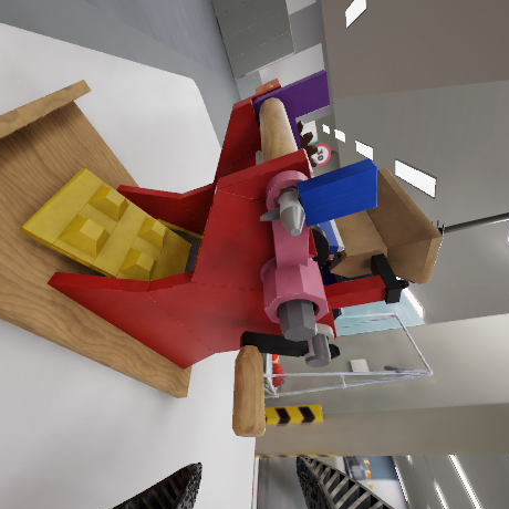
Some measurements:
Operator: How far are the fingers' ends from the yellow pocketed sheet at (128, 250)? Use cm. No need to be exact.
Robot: 16 cm.
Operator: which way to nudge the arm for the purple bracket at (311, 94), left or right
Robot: Right.
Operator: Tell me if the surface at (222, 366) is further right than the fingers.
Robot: No.
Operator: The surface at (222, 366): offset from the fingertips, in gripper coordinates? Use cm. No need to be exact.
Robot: Left: 4 cm, down: 9 cm, forward: 27 cm.
